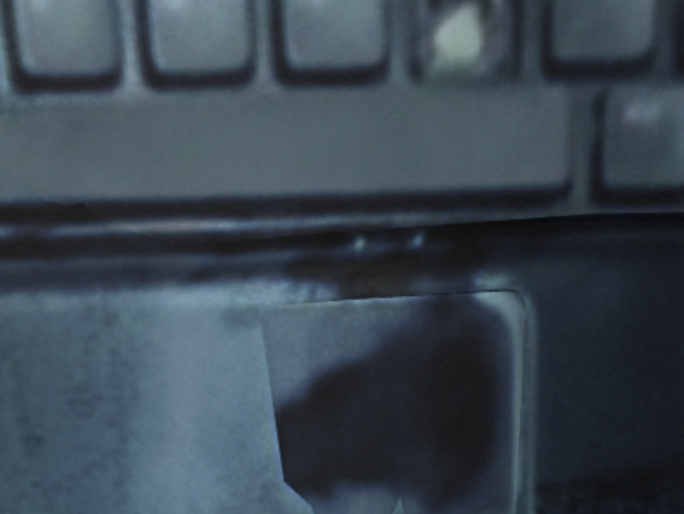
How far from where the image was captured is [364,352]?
0.155 m

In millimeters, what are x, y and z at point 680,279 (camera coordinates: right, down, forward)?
(52, 4, 153)

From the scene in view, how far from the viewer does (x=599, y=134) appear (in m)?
0.147

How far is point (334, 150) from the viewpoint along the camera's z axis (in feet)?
0.485

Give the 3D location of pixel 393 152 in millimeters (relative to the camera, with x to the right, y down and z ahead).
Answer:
(7, -15, 148)

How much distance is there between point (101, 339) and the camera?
15.5cm

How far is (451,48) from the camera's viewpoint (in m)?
0.144

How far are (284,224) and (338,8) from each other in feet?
0.104

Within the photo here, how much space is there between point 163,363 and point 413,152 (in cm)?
5.0

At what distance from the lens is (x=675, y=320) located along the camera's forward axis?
155 mm

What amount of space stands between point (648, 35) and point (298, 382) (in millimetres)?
72

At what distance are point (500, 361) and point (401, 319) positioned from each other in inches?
0.67

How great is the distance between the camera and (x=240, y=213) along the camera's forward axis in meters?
0.150

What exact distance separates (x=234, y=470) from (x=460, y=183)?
0.058 metres

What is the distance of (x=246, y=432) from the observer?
158 millimetres

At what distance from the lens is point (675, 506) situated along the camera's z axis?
0.162 meters

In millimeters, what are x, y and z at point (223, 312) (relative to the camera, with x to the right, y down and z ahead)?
(-18, 9, 154)

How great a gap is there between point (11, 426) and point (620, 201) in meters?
0.100
